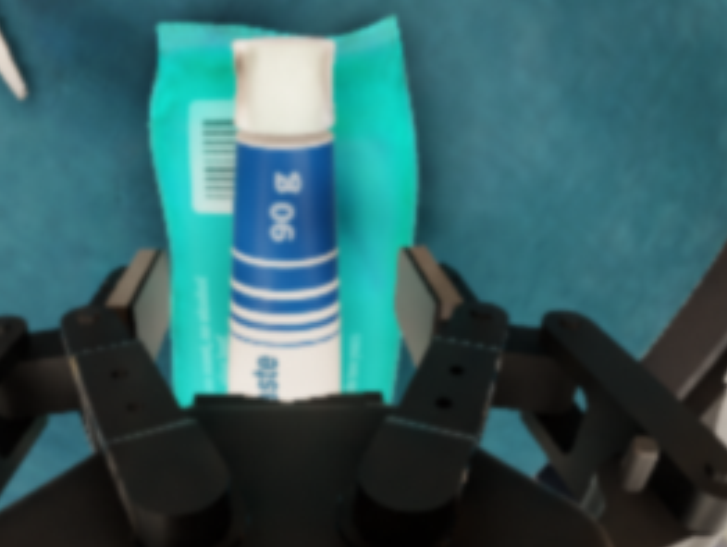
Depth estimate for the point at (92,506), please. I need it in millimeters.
60

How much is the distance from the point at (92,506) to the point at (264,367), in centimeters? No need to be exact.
13

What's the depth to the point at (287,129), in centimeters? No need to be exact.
15

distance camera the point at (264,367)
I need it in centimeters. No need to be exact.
19

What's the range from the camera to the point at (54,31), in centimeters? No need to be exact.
19

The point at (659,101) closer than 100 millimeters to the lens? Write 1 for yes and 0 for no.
0

